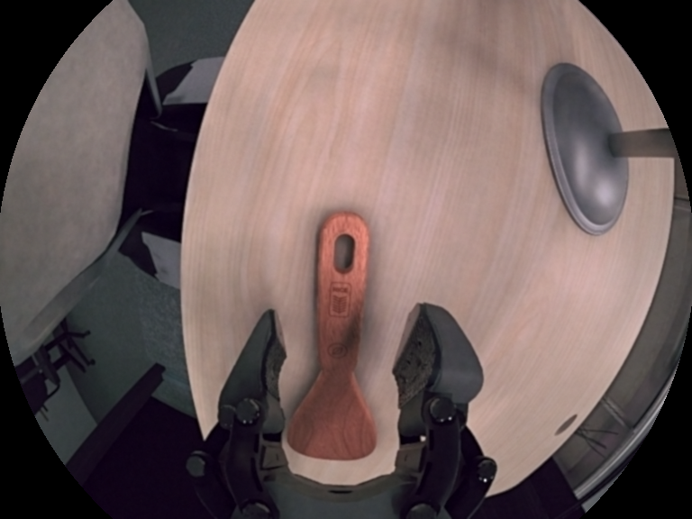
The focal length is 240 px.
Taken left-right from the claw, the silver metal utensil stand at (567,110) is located 15.5 cm to the right.
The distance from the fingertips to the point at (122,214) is 38.7 cm.
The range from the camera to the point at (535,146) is 11.0 cm.
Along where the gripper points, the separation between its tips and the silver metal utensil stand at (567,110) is 7.7 cm.
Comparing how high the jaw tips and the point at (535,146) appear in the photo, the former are lower.
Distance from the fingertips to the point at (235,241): 7.2 cm.
